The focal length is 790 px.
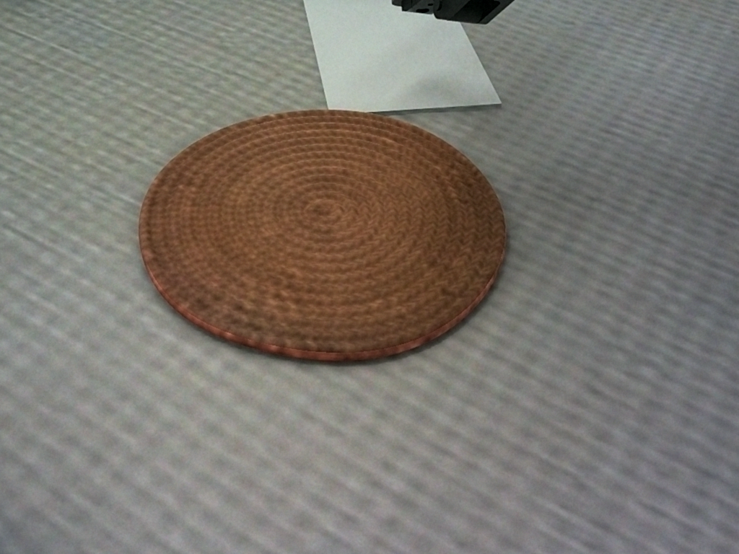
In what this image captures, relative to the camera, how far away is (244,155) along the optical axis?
1.210 feet

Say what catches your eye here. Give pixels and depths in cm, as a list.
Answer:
- brown round woven coaster (303, 245): 32.8 cm

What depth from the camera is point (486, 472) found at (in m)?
0.265

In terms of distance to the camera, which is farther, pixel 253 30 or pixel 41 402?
pixel 253 30

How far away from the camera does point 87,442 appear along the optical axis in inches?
10.48

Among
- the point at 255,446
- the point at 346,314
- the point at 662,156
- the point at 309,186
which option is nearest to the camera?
the point at 255,446

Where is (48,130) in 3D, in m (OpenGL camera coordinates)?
(-0.158, 0.072, -0.388)

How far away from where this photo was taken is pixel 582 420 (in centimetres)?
28.2

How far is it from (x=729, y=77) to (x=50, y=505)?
413mm

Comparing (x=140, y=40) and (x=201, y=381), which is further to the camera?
(x=140, y=40)

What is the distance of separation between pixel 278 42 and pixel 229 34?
0.030m

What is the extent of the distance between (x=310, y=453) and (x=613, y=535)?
0.101 metres

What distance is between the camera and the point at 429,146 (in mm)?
381

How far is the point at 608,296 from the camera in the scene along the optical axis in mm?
326

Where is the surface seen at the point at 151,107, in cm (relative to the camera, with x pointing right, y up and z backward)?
(-11.2, 8.7, -40.5)

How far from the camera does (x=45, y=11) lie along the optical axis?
46.9cm

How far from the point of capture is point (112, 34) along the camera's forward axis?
45.4 cm

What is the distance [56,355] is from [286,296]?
0.287 feet
